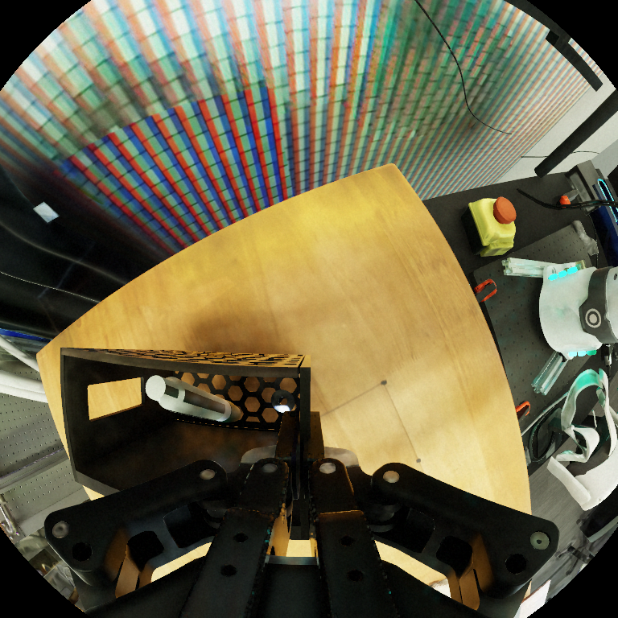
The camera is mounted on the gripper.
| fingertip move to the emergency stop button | Right 282 mm, up 162 mm, forward 235 mm. |
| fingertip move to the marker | Left 56 mm, up 7 mm, forward 12 mm. |
